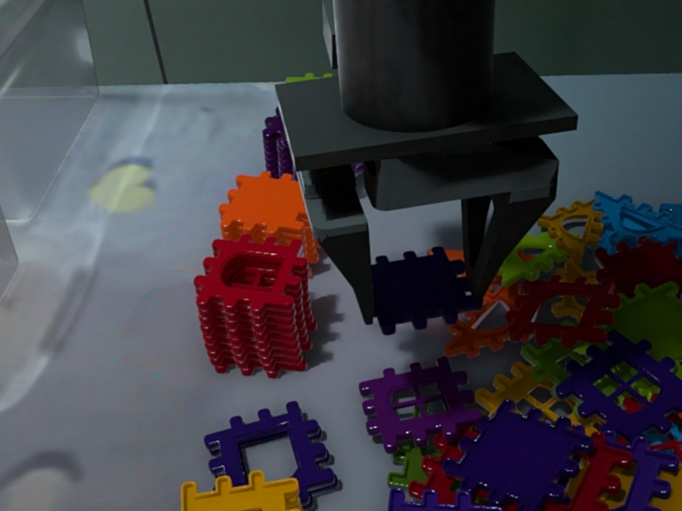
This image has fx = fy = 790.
Operator: What is the Euclidean distance between the plain dark blue tile at 502,451 and pixel 538,420?
Robot: approximately 2.2 cm
Operator: Now determine: the plain dark blue tile at 502,451 or pixel 309,233, which is farther from the camera?
Robot: pixel 309,233
Operator: At what distance from the camera does pixel 582,394 appear?
Robot: approximately 37.5 cm
Operator: the depth at pixel 257,28?
Robot: approximately 108.3 cm
Operator: Pixel 309,233 is how far from pixel 582,394?
Robot: approximately 17.9 cm
Operator: Which is further into the scene, pixel 572,68 or pixel 602,403?
Robot: pixel 572,68
